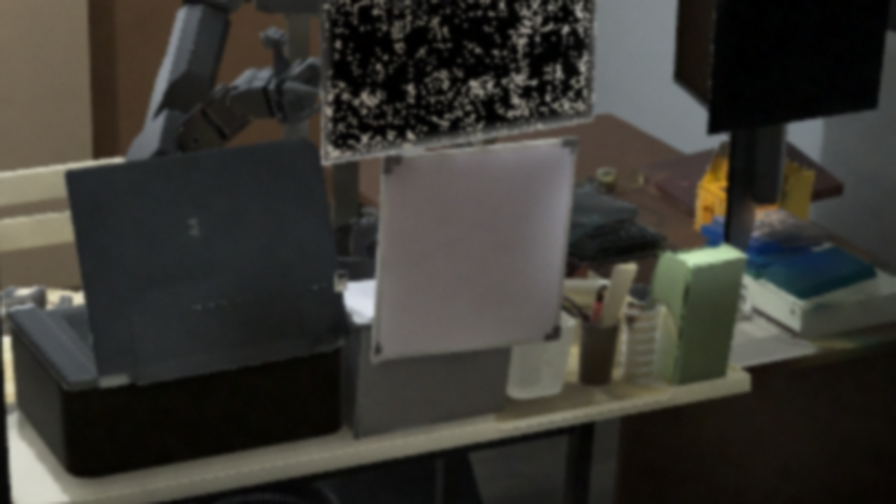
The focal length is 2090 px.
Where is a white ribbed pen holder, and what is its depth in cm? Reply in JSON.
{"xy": [635, 340], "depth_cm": 322.7}
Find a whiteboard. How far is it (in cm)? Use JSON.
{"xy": [503, 247], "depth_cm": 300.5}
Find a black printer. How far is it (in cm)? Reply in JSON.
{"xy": [199, 351], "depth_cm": 296.0}
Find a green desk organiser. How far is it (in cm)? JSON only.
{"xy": [705, 285], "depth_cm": 318.5}
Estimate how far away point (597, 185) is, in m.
4.19
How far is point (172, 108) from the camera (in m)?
3.59
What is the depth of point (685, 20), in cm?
420.0
